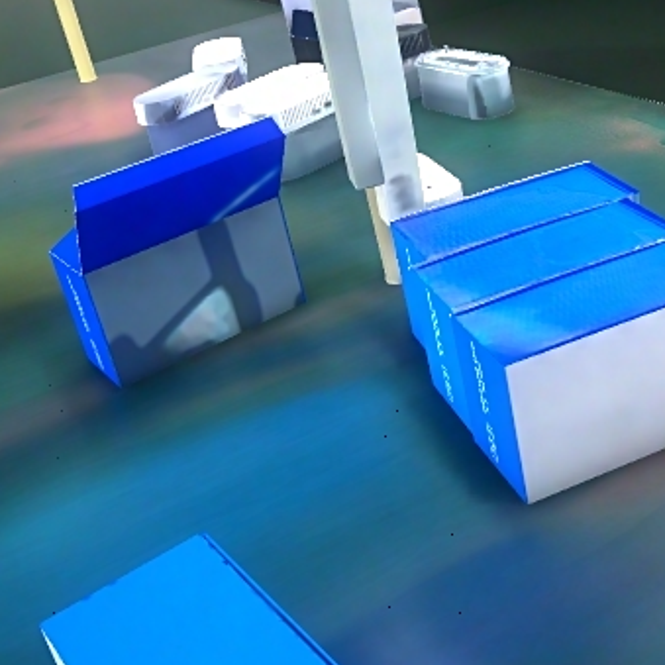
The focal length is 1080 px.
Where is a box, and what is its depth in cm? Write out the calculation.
Pixel: (204, 252)
Opposite edges: (67, 297), (284, 218)
Size in the image = √((284 - 67)² + (297 - 218)²) = 231 px
Real size ≈ 18.9 cm
Depth = focal length × real size / size in the image = 1080 × 18.9 / 231 = 88.4 cm
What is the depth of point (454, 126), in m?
1.353
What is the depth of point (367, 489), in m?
0.703
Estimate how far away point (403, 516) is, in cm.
67.2
